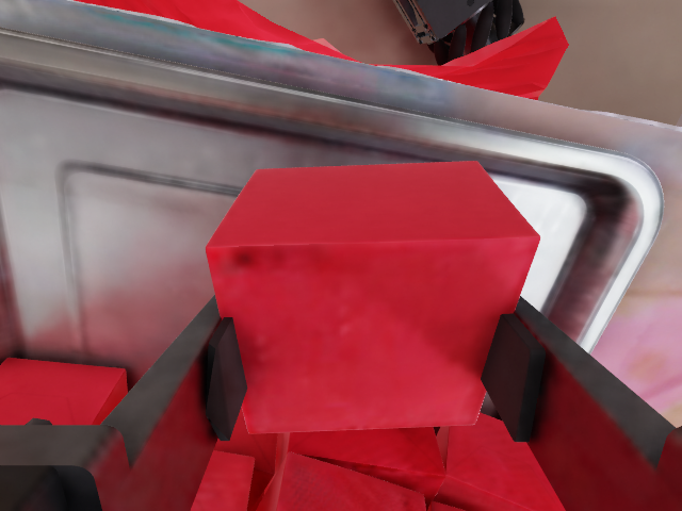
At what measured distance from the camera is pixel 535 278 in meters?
0.202

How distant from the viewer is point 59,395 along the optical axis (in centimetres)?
18.5

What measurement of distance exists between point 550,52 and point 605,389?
0.366 meters

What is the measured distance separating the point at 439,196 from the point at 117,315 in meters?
0.173

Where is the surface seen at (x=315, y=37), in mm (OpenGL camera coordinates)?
(-50, 439, -812)

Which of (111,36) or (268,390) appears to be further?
(111,36)

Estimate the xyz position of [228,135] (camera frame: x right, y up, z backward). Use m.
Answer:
(-0.046, 0.049, -0.165)

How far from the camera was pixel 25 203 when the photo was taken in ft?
0.569

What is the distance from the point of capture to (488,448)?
206 mm

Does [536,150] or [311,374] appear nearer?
[311,374]

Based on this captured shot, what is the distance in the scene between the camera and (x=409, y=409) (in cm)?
11.2

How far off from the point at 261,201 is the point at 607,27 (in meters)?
1.034

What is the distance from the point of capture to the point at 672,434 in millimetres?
48

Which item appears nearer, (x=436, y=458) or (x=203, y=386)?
(x=203, y=386)

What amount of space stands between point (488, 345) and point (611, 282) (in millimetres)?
123

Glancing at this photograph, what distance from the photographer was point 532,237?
0.264 ft

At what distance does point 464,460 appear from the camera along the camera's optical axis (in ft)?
0.645
